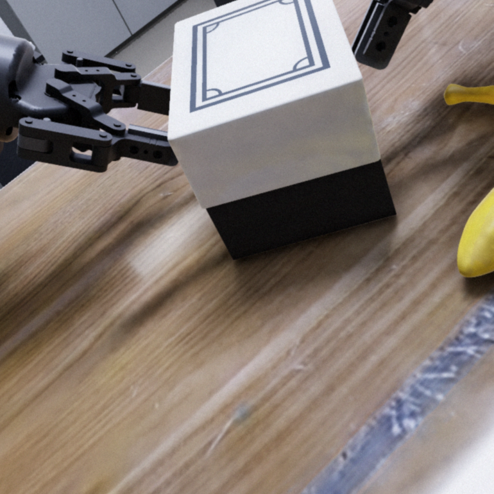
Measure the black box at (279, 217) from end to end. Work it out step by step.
Actual span ≈ 11.3 cm
Endpoints: (219, 234), (388, 187)
Span in pixels = √((388 - 219)² + (234 - 187)²) = 175 px
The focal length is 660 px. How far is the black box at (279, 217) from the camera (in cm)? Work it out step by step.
Distance = focal length × actual span / span in pixels = 660 × 11.3 / 175 = 42.6 cm
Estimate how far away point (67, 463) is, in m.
0.406
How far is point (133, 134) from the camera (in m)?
0.440
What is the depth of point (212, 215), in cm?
43.7
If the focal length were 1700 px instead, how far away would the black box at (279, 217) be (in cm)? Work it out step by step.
Distance = focal length × actual span / span in pixels = 1700 × 11.3 / 175 = 109.8 cm
